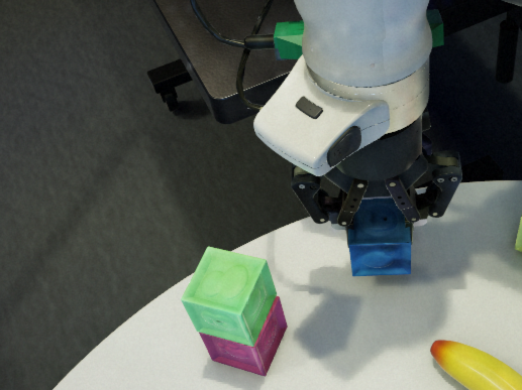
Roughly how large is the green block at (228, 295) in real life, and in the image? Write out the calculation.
True size: about 7.5 cm
Opposite edges: (217, 337), (240, 254)
Apparent size = sqrt((240 - 217)^2 + (337 - 254)^2) = 86 px
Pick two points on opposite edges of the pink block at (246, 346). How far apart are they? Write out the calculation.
True size: about 6.9 cm
Opposite edges: (217, 361), (286, 328)
Apparent size = sqrt((286 - 217)^2 + (361 - 328)^2) = 76 px
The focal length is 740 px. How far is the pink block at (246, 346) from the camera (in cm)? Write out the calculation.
Depth = focal length * true size / apparent size = 740 * 6.9 / 76 = 67.2 cm
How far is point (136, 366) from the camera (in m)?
0.673
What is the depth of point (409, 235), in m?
0.638
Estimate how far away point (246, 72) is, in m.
0.762
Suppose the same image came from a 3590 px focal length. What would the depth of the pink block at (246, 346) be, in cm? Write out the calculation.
Depth = focal length * true size / apparent size = 3590 * 6.9 / 76 = 325.9 cm
